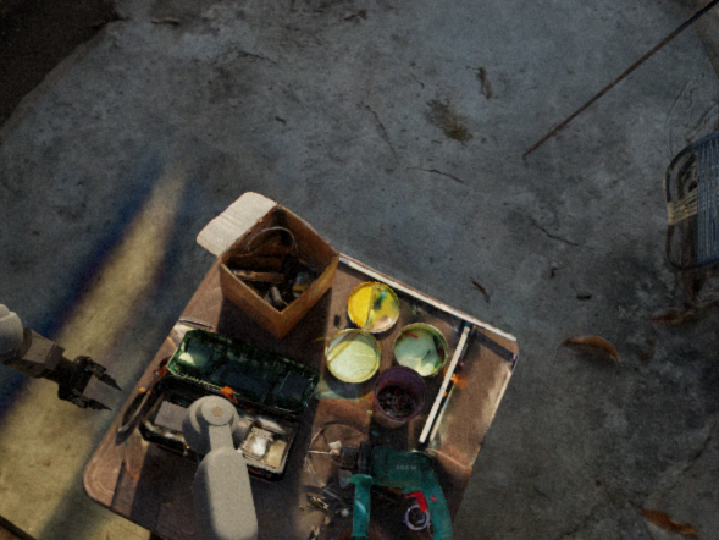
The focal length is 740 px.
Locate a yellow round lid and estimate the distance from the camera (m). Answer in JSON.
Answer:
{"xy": [368, 302], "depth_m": 1.826}

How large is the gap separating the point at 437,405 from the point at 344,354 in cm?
24.7

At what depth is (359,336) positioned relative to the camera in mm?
1789

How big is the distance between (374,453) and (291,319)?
0.354 m

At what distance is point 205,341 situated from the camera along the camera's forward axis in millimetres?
1731

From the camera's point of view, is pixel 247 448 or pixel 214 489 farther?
pixel 247 448

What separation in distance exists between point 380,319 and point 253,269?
0.335m

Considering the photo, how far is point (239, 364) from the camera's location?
67.16 inches

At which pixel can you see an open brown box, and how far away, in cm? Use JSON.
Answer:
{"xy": [304, 277], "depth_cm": 177.0}

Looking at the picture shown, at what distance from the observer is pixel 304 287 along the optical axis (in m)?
1.751

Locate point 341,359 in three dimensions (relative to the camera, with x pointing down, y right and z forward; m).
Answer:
(0.212, -0.043, 1.761)

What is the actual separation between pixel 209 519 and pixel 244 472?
0.302 feet

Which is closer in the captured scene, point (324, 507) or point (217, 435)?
point (217, 435)

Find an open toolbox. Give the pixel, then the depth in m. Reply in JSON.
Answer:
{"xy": [249, 380], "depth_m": 1.652}

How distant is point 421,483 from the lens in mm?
1613

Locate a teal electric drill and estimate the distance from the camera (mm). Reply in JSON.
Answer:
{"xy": [387, 463], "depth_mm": 1616}

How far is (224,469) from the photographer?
1.180m

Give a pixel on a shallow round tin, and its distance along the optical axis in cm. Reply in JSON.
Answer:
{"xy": [402, 351], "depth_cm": 178.5}

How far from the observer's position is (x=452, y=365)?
1777mm

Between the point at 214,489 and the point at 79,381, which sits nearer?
the point at 214,489

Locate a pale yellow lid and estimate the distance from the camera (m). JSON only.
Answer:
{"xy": [354, 365], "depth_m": 1.759}

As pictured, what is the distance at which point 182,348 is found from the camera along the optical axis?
169.1 centimetres

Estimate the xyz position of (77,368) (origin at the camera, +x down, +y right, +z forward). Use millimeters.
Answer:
(190, -545, 1446)
